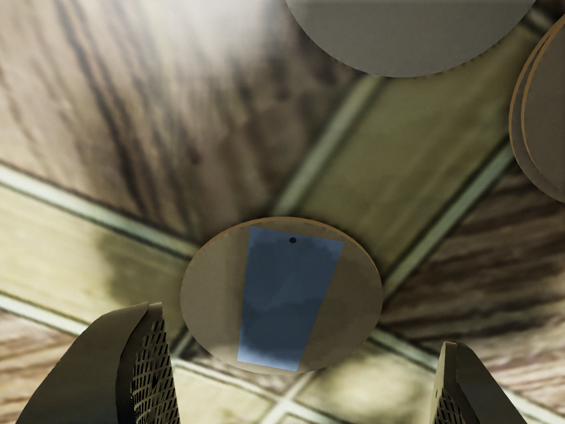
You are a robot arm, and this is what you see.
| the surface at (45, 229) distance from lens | 13.8 cm. |
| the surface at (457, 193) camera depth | 13.4 cm. |
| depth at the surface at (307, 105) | 12.2 cm. |
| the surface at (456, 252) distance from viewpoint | 14.3 cm. |
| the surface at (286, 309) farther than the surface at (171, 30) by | 3.7 cm. |
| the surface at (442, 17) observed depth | 10.9 cm. |
